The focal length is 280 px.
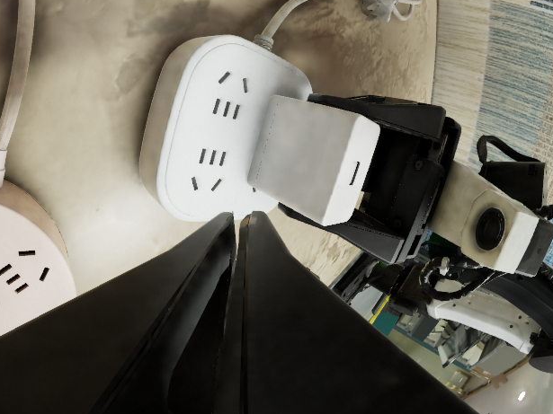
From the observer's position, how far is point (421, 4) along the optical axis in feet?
0.994

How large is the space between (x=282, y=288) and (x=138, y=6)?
0.454 ft

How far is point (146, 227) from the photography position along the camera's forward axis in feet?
0.511

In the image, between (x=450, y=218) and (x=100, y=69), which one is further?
(x=450, y=218)

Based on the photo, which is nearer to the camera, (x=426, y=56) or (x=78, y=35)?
(x=78, y=35)

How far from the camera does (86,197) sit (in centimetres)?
12.1

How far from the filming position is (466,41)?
0.392 meters

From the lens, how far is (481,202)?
0.111m

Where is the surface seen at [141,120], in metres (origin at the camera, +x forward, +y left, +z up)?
(0.127, 0.069, 0.044)

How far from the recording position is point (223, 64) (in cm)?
11.4

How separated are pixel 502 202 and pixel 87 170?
0.646ft

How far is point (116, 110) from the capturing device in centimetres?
11.5

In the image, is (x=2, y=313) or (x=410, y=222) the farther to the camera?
(x=410, y=222)

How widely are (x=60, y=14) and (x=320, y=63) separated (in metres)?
0.188

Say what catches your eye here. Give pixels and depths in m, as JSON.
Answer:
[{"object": "white bundled cord", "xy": [381, 3], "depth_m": 0.192}, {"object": "white power cord", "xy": [297, 2], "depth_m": 0.144}, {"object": "white plug", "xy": [327, 170], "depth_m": 0.122}, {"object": "white square power strip", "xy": [241, 75], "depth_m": 0.124}, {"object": "power strip cord", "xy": [14, 87], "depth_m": 0.064}]

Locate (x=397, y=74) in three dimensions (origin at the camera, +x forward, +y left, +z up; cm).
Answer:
(31.9, -16.3, 17.3)

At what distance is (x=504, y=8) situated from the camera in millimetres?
292

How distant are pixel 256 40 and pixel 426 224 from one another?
0.158 metres
